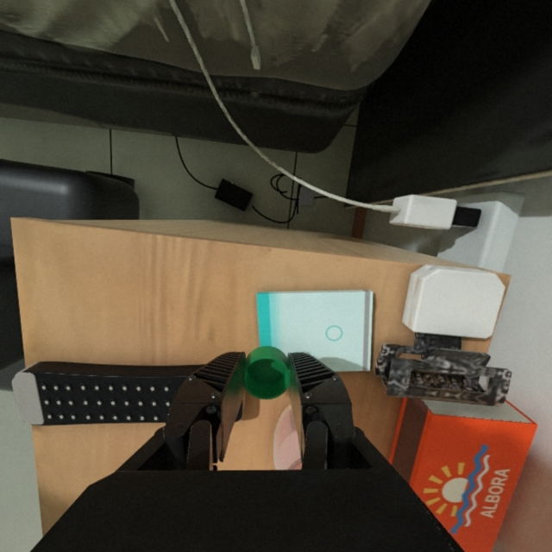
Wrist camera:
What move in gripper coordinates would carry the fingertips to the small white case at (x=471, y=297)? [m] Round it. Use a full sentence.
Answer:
In the end effector's own frame, reaching the small white case at (x=471, y=297) takes a move of 0.15 m right, 0.04 m up and 0.02 m forward.
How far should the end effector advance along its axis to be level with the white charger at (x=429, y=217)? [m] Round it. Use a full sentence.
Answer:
Along the gripper's pointing direction, the white charger at (x=429, y=217) lies ahead of the fingertips by 0.08 m.
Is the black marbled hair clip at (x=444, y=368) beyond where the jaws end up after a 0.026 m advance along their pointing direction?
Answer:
no
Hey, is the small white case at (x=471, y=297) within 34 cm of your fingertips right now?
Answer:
yes
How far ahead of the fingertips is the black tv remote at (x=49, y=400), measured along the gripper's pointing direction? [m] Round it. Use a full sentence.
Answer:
Moving straight along its axis, the tool tip reaches the level of the black tv remote at (x=49, y=400) after 0.03 m.
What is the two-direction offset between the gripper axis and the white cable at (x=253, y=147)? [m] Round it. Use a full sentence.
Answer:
The sideways and vertical offset from the gripper's axis to the white cable at (x=253, y=147) is 0.02 m left and 0.19 m up.
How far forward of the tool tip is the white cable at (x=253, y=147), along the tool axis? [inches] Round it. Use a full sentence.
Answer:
Depth-wise, along the approach, the white cable at (x=253, y=147) lies in front of the fingers by 6 in.
